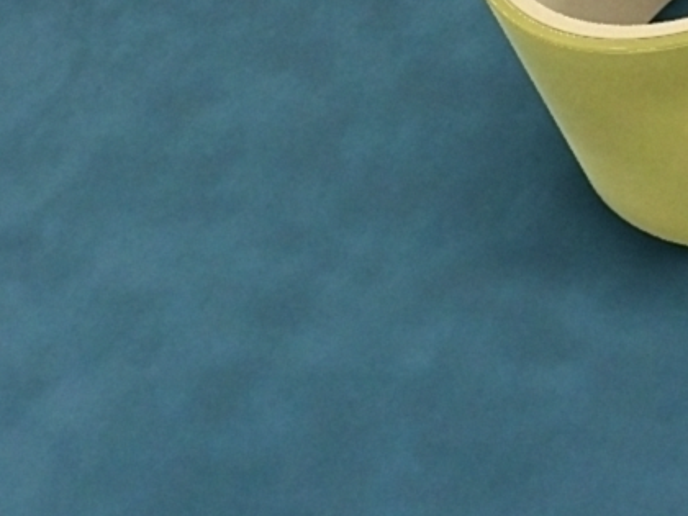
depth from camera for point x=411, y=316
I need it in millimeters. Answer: 446 mm
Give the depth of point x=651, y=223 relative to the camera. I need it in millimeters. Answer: 427 mm
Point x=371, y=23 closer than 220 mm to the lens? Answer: No
